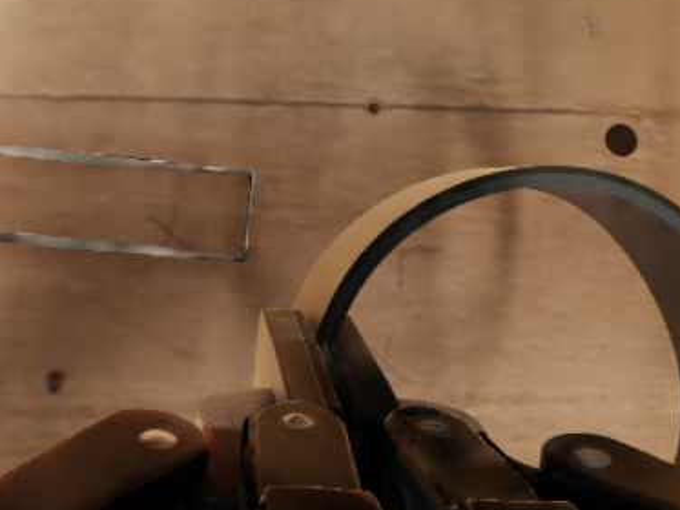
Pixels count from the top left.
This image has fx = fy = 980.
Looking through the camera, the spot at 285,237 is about 26.9 centimeters away.
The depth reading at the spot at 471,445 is 12.8 centimeters.
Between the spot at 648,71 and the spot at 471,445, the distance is 18.9 centimeters.
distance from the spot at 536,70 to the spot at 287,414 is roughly 18.0 centimeters
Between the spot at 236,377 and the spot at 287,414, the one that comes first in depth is the spot at 287,414.
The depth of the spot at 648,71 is 28.8 centimeters.
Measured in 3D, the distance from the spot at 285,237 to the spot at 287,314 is 10.4 centimeters.
